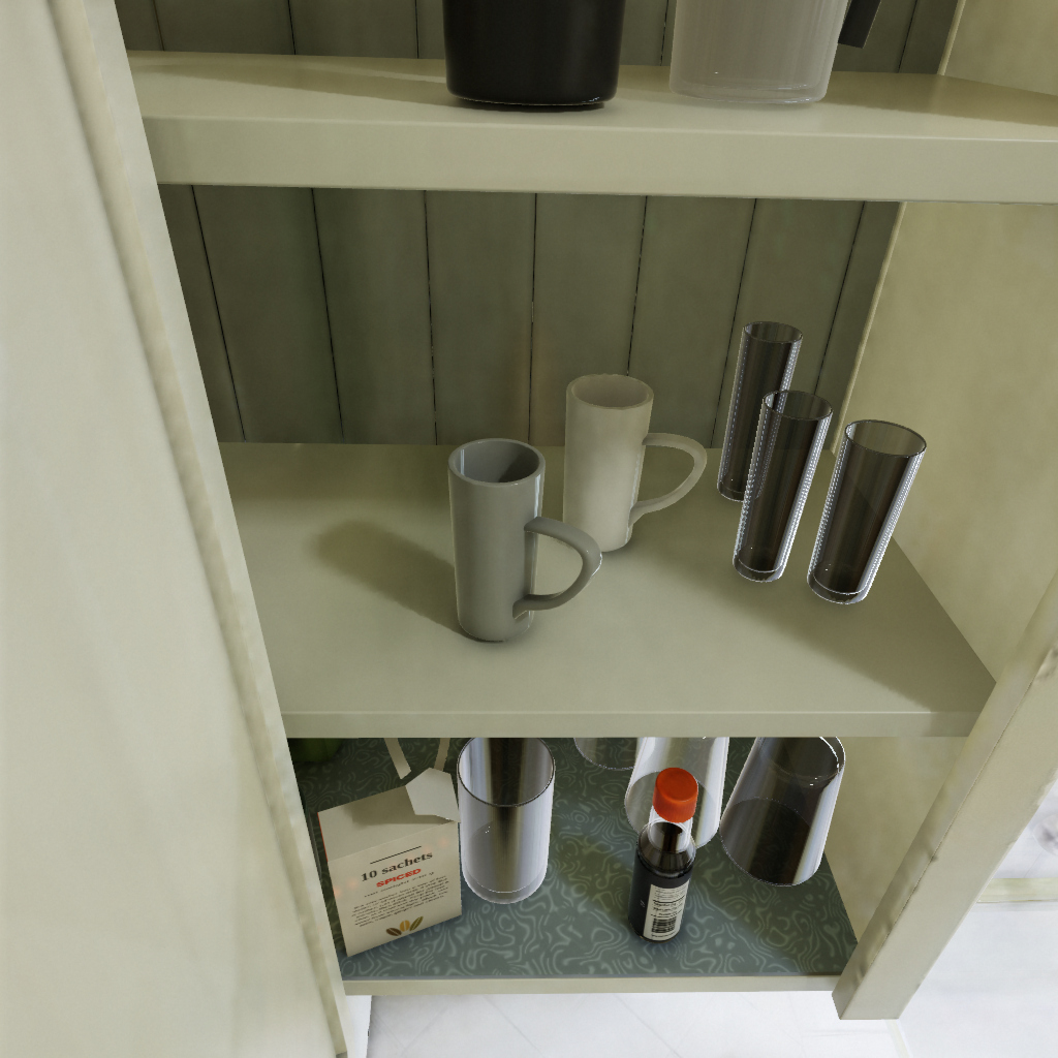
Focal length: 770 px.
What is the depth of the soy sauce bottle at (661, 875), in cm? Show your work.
Actual span ≈ 4.3 cm
Edges: (633, 870), (690, 882)
Span in pixels = √((690 - 633)² + (882 - 870)²) = 58 px
Distance from the camera = focal length × actual span / span in pixels = 770 × 4.3 / 58 = 57.1 cm
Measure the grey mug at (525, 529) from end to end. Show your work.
Actual span ≈ 11.0 cm
Edges: (520, 441), (532, 619)
Span in pixels = √((532 - 520)² + (619 - 441)²) = 178 px
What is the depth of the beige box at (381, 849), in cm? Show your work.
Actual span ≈ 9.4 cm
Edges: (327, 861), (457, 833)
Span in pixels = √((457 - 327)² + (861 - 833)²) = 133 px
Distance from the camera = focal length × actual span / span in pixels = 770 × 9.4 / 133 = 54.4 cm
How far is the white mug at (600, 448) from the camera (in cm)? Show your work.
Actual span ≈ 9.2 cm
Edges: (566, 409), (656, 510)
Span in pixels = √((656 - 566)² + (510 - 409)²) = 135 px
Distance from the camera = focal length × actual span / span in pixels = 770 × 9.2 / 135 = 52.5 cm
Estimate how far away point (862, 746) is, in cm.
61.6
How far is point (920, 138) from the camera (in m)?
0.26
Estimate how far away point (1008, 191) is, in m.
0.27
